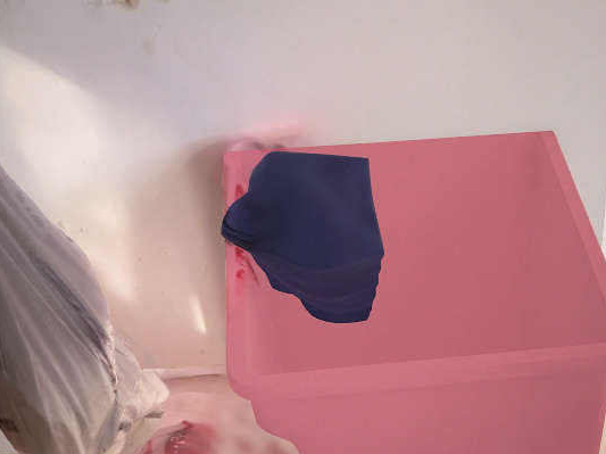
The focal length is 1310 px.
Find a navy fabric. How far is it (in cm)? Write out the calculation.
Pixel: (339, 233)
Endpoints: (220, 228), (383, 243)
Apparent size = √((383 - 220)² + (243 - 228)²) = 164 px
Actual size ≈ 14.1 cm
Depth = focal length × actual size / apparent size = 1310 × 14.1 / 164 = 112.6 cm
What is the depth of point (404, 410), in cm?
106.3
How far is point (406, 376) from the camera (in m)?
1.016
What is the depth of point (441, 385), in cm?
104.6
